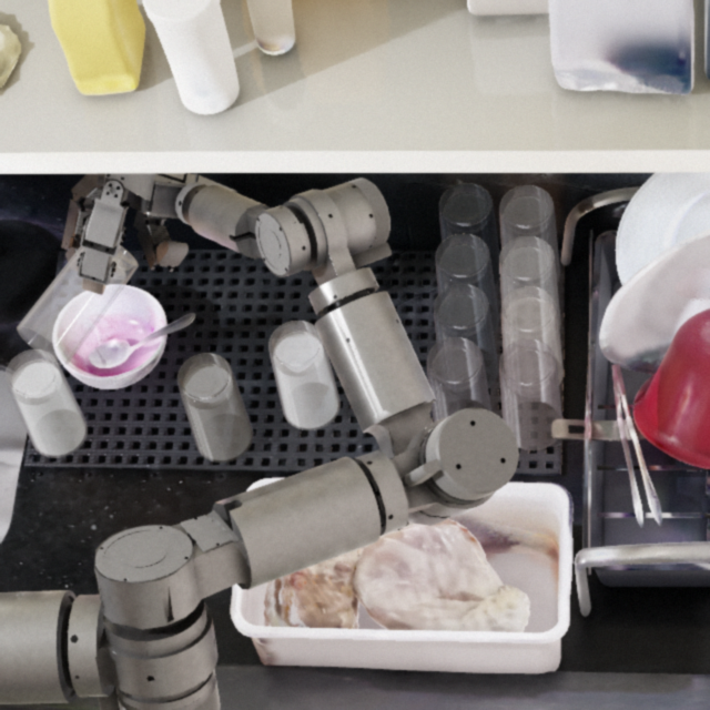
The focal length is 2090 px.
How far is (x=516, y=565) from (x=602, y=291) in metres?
0.321

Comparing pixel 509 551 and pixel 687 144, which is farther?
pixel 509 551

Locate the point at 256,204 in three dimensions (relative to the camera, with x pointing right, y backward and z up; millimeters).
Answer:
(-90, -1911, 137)

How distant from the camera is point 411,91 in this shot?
1.805 metres

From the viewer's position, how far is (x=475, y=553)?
6.729 feet

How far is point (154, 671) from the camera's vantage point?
5.572 feet

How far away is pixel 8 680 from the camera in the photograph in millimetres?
1714

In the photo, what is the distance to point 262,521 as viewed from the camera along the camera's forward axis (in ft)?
5.607

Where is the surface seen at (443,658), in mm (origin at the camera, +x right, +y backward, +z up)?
(86, -2040, -296)

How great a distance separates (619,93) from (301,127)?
0.273 m

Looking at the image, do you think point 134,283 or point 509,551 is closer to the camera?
point 509,551

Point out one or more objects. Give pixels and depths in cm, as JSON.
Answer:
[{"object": "translucent cup", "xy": [298, 387], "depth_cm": 217.6}, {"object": "white jar", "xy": [196, 20], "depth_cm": 170.6}, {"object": "bent silver bar", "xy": [614, 556], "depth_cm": 199.3}]

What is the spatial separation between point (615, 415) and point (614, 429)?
0.090 meters

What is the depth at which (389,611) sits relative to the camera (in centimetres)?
202.1

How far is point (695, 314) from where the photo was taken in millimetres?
2192

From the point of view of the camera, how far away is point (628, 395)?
2.228m

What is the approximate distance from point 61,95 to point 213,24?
188 millimetres

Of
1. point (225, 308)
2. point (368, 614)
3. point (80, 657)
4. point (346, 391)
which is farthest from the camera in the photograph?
point (225, 308)
